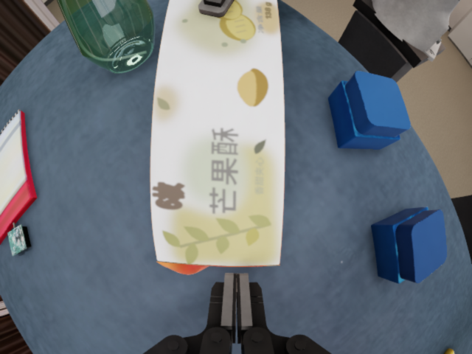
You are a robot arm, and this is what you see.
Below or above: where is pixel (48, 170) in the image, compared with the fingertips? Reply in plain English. Pixel (48, 170) appears above the fingertips in the image.
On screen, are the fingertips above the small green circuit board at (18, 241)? No.
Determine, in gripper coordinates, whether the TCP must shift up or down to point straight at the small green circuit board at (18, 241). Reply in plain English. To aim directly at the small green circuit board at (18, 241), the end effector must shift, in its own frame, down.
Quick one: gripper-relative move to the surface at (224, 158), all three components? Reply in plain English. Getting the fingertips onto the surface at (224, 158) requires moving 0.8 centimetres left, 6.5 centimetres up and 4.9 centimetres forward.
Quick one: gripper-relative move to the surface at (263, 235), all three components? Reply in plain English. Getting the fingertips onto the surface at (263, 235) requires moving 1.8 centimetres right, 1.7 centimetres up and 3.3 centimetres forward.
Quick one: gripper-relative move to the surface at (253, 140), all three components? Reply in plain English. Getting the fingertips onto the surface at (253, 140) requires moving 1.1 centimetres right, 7.6 centimetres up and 5.3 centimetres forward.
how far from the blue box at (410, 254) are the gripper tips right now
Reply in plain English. The separation between the fingertips and the blue box at (410, 254) measures 15.6 centimetres.
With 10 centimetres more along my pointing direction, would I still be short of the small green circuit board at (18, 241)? No
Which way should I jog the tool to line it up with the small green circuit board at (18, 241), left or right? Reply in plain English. Compared with the jaws, the small green circuit board at (18, 241) is off to the left.
